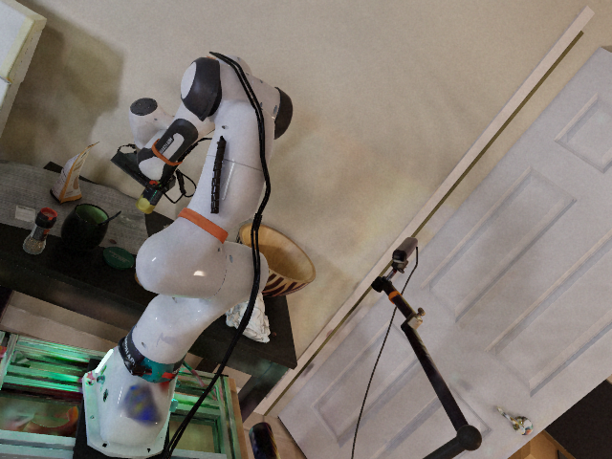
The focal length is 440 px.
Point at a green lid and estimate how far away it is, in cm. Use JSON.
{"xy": [119, 260], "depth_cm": 124.2}
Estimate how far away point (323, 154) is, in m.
1.565
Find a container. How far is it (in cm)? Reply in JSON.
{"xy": [37, 232], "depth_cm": 106.1}
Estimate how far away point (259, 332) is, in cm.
132.1
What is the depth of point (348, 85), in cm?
146.1
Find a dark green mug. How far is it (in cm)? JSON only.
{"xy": [80, 229], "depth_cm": 112.8}
